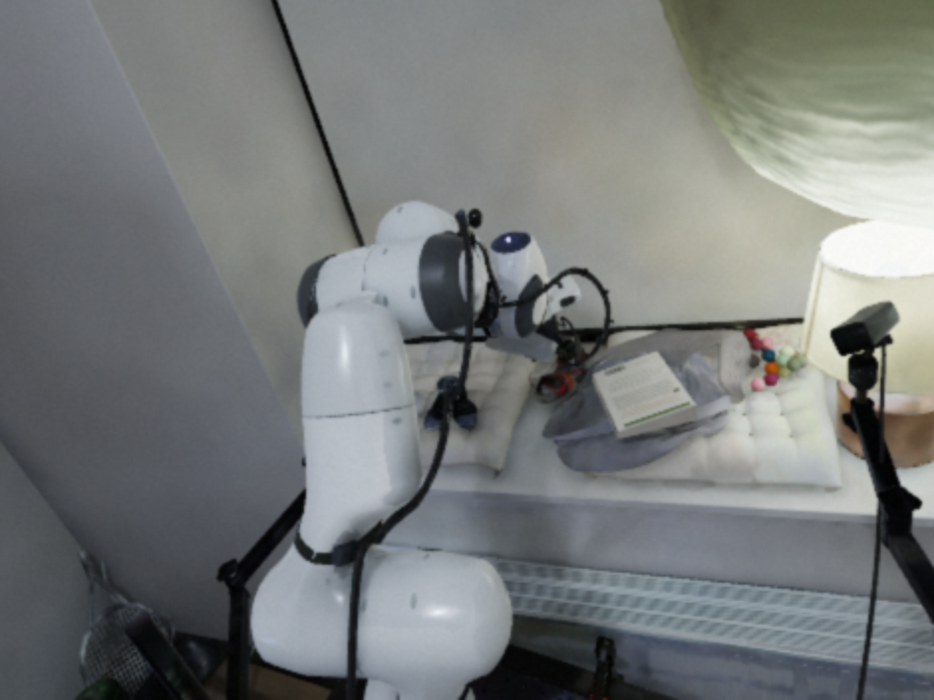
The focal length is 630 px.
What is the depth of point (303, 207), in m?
1.399
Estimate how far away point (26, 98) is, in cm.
108.1
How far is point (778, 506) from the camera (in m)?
1.017
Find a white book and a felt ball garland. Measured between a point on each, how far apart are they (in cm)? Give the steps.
White book: pixel (656, 394), depth ~ 111.5 cm
Felt ball garland: pixel (781, 366), depth ~ 116.0 cm
Offset in the image plane ~ 24.9 cm
Depth offset = 116.0 - 111.5 = 4.5 cm
Total distance = sqrt(offset in the image plane**2 + depth offset**2) = sqrt(24.9**2 + 4.5**2) = 25.3 cm
